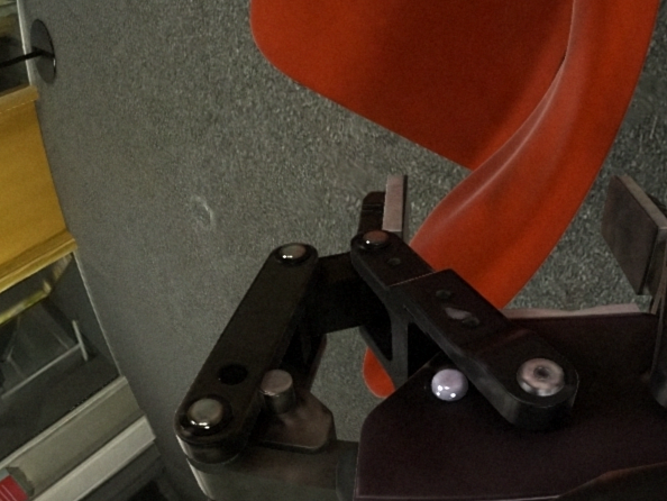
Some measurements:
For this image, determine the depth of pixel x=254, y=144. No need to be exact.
Looks like 151 centimetres.

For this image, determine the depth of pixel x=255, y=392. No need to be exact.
Looks like 8 centimetres.

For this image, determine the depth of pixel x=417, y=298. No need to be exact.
Looks like 9 centimetres.

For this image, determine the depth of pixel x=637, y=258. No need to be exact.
Looks like 13 centimetres.

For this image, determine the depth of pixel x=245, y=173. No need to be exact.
Looks like 160 centimetres.

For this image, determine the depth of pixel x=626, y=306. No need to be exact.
Looks like 9 centimetres.

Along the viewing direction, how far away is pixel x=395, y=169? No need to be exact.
122 centimetres or so.

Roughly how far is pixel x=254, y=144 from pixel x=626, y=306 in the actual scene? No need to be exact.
I'd say 148 centimetres.

